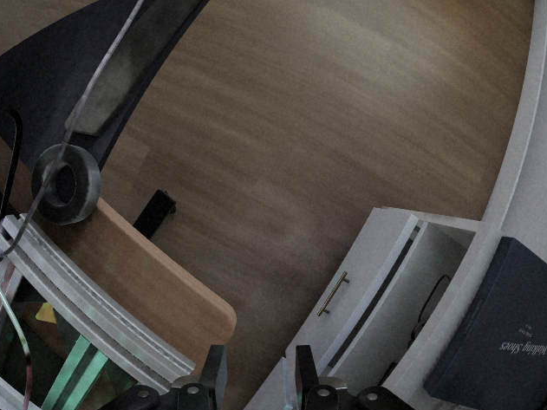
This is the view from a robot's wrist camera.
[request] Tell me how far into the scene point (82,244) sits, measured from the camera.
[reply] Approximately 28.5 cm.
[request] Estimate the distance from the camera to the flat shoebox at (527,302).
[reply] Approximately 37.2 cm.
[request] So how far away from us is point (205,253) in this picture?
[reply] Approximately 100.7 cm.
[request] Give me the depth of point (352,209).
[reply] Approximately 101.0 cm.
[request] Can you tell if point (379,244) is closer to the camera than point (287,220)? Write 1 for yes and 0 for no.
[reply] 1
